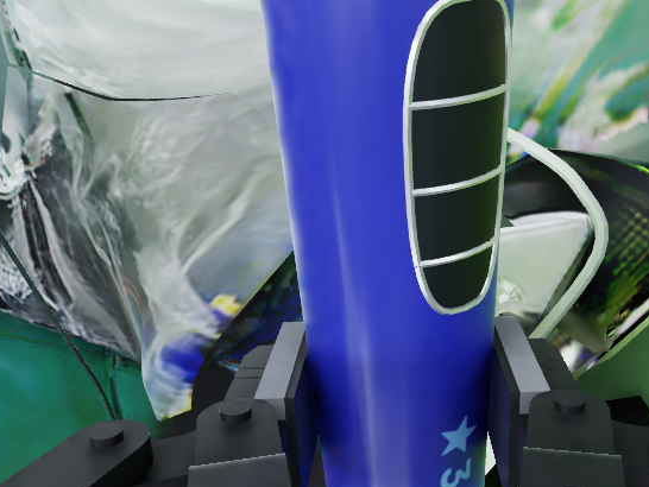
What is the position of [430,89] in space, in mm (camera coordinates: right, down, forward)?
(15, -22, 107)

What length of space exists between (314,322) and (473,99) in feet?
0.157

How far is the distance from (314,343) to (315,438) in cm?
2.5

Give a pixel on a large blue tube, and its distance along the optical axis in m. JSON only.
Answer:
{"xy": [389, 335], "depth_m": 0.124}

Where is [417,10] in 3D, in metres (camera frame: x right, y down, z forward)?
(0.013, -0.031, 0.103)

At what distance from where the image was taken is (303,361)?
0.136 m

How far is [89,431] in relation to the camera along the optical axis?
0.112m

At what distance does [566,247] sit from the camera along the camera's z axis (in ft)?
1.047

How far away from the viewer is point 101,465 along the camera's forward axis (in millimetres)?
106

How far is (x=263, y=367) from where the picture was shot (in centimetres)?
14.5

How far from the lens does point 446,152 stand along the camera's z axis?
112 mm

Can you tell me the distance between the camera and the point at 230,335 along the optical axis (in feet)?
1.270

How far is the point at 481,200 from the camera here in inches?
4.67

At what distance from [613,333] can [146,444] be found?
0.760 ft
